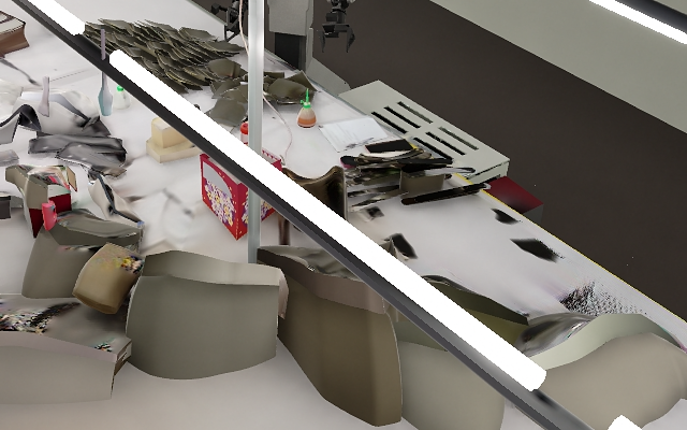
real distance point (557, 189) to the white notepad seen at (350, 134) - 1.52 meters
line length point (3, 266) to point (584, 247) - 2.58 meters
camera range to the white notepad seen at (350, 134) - 4.01 meters
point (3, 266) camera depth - 3.27 meters
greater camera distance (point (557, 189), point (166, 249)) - point (557, 189)
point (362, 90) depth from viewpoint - 4.62 meters
